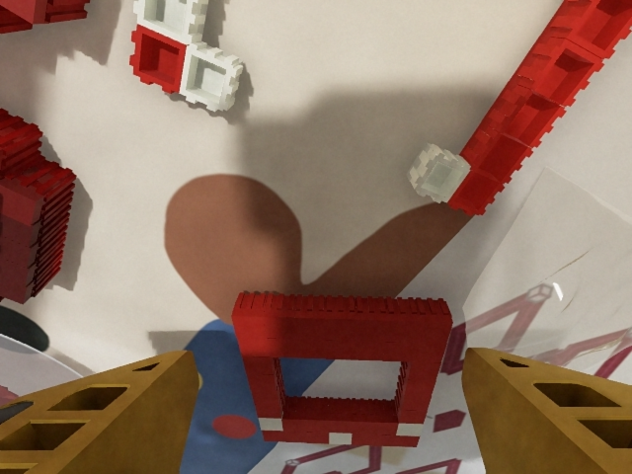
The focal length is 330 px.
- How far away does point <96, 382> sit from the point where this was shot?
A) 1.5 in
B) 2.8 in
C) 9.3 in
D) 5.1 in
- B
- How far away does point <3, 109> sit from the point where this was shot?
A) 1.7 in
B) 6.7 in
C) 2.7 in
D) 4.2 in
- C
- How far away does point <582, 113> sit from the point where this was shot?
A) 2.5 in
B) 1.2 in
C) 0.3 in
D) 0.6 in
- A
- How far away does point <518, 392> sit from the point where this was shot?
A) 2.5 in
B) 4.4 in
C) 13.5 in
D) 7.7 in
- A
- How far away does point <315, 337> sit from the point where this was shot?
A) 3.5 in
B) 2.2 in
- A
